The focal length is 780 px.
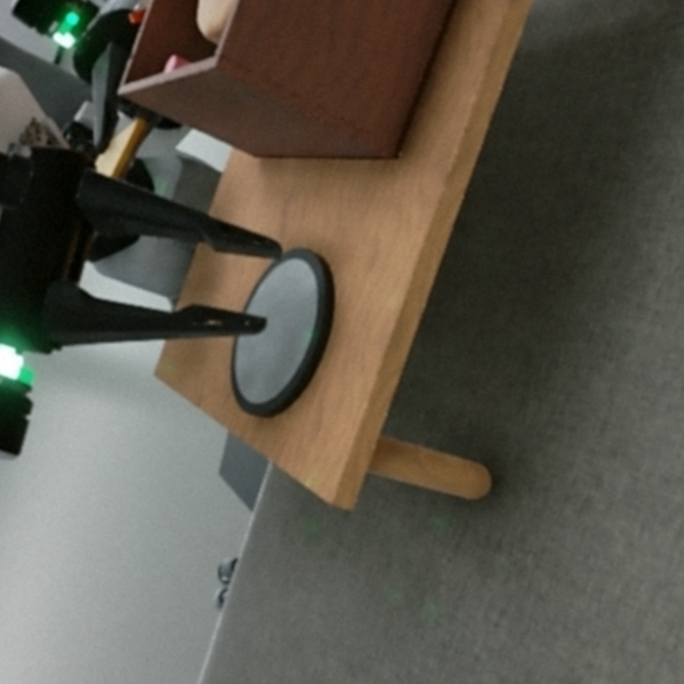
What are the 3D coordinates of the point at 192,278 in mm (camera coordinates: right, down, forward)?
(-84, -35, 424)

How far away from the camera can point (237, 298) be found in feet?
1.209

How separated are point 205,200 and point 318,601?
0.357 meters

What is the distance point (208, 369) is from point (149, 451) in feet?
4.304

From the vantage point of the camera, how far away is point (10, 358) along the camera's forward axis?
0.881 ft

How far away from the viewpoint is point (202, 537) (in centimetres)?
131.1

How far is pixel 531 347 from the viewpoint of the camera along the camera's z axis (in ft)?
1.042

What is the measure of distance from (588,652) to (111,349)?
6.325 ft

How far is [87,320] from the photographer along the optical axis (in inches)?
10.68

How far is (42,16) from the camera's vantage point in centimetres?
43.2

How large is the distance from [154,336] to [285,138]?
0.327ft

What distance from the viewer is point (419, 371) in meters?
0.372

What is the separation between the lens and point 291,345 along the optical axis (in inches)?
11.88

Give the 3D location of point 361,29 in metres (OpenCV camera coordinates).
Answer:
(0.005, -0.106, 0.266)

